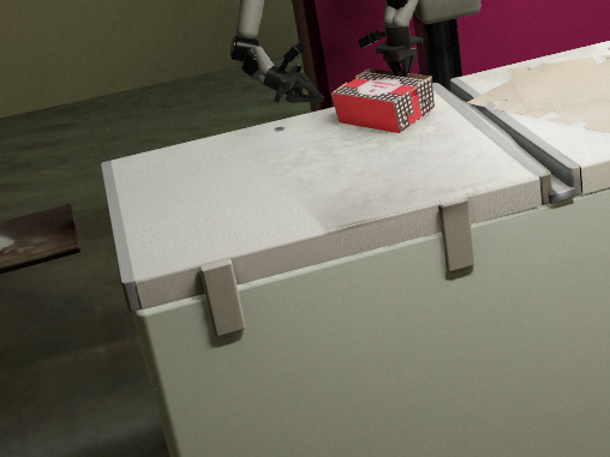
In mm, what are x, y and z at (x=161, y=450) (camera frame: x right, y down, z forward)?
(-385, 594, 2835)

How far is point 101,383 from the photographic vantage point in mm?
3167

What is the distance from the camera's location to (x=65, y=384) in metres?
3.193

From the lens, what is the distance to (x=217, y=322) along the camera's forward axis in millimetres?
1951

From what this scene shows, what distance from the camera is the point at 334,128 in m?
2.395

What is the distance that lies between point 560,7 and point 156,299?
2096mm

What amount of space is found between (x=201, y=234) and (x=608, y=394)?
3.153ft

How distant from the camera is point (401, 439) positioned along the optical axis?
7.163 feet

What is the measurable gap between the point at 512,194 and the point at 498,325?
0.289 meters

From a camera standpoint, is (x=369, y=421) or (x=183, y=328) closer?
(x=183, y=328)

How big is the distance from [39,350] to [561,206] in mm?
1969

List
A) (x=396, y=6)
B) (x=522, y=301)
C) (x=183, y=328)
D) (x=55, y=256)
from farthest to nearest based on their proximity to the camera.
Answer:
(x=55, y=256) → (x=396, y=6) → (x=522, y=301) → (x=183, y=328)

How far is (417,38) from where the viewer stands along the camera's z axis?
237.2 cm

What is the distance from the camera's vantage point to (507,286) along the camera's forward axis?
2.090 metres

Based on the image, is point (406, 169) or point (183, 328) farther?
point (406, 169)

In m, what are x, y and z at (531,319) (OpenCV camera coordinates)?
(0.465, 0.186, 2.139)

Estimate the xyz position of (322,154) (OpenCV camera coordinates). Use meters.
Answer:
(0.038, -0.165, 2.275)

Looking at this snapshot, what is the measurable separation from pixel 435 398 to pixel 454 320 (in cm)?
18.2

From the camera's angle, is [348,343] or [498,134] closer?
[348,343]

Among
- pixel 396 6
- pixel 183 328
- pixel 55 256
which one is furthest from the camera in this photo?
pixel 55 256

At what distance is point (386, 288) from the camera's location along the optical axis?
2.022m

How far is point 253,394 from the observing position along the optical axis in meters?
2.047

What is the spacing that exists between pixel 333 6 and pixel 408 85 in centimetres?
101.0
